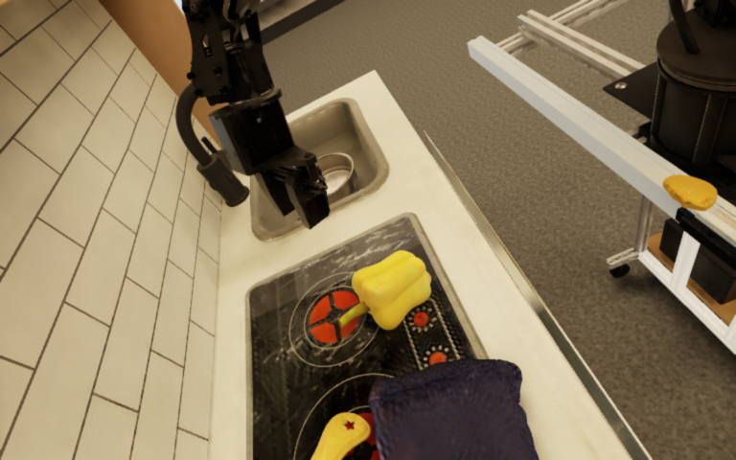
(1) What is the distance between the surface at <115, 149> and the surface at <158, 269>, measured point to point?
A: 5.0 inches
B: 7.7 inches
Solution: A: 5.0 inches
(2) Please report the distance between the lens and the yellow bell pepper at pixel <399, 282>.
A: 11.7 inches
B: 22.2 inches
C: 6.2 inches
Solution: A: 11.7 inches
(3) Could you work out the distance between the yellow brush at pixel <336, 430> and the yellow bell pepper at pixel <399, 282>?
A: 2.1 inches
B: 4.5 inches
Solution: B: 4.5 inches
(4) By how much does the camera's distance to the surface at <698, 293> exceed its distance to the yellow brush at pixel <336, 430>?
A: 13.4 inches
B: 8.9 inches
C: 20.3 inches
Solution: C: 20.3 inches
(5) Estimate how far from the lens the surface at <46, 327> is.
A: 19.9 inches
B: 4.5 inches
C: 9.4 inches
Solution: C: 9.4 inches
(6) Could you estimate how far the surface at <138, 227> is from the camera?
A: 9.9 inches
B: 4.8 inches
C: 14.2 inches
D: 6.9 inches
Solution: C: 14.2 inches
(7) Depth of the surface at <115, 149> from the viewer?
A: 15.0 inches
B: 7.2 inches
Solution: A: 15.0 inches
